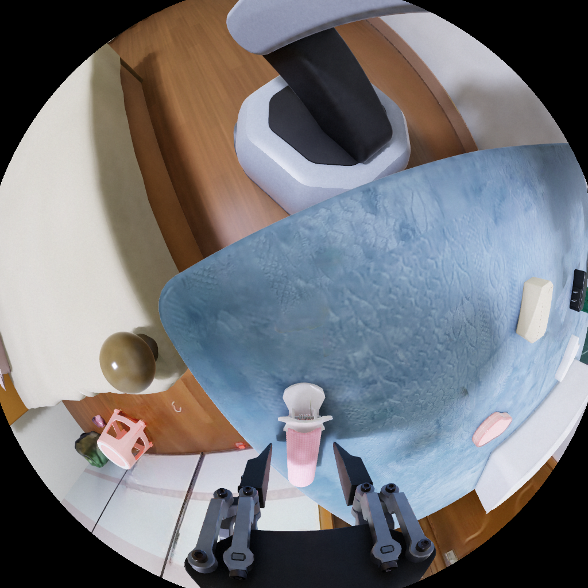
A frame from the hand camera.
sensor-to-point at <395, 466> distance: 6.5 inches
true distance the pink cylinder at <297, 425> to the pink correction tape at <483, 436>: 9.7 inches
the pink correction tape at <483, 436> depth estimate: 5.7 inches
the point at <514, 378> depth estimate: 5.7 inches
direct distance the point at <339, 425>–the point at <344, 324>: 3.4 inches
